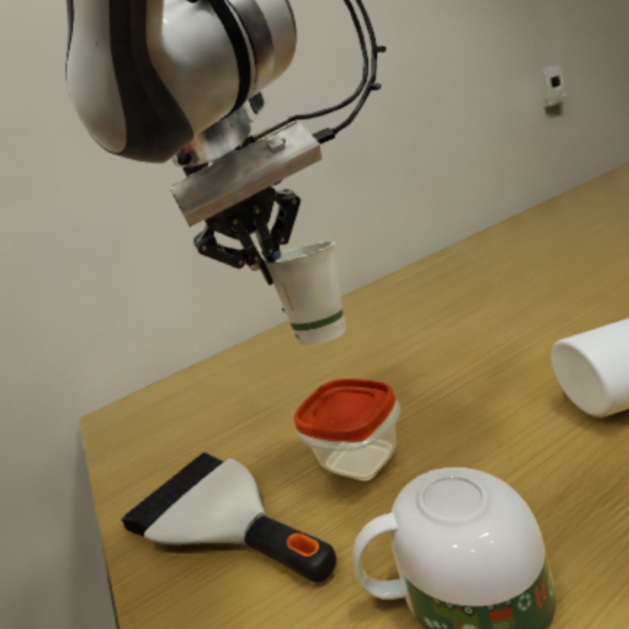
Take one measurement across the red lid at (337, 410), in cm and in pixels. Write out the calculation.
True size ~ 11.7 cm
Edges: (297, 410), (391, 410)
Apparent size = 391 - 297 = 94 px
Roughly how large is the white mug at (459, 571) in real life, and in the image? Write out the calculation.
True size ~ 13.1 cm
Edges: (423, 627), (513, 489)
Apparent size = sqrt((513 - 423)**2 + (627 - 489)**2) = 165 px
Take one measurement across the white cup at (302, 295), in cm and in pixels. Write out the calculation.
True size ~ 7.1 cm
Edges: (279, 300), (338, 289)
Apparent size = sqrt((338 - 279)**2 + (300 - 289)**2) = 60 px
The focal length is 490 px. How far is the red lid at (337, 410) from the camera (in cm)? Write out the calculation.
Distance from the camera = focal length * true size / apparent size = 490 * 11.7 / 94 = 61.0 cm
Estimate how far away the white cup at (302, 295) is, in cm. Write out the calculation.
Distance from the camera = focal length * true size / apparent size = 490 * 7.1 / 60 = 58.0 cm
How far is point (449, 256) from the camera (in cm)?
131.2
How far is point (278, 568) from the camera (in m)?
0.494
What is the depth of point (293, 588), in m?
0.466
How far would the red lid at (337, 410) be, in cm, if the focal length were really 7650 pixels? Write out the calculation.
Distance from the camera = focal length * true size / apparent size = 7650 * 11.7 / 94 = 952.2 cm
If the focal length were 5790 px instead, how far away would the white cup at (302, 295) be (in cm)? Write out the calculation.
Distance from the camera = focal length * true size / apparent size = 5790 * 7.1 / 60 = 685.1 cm
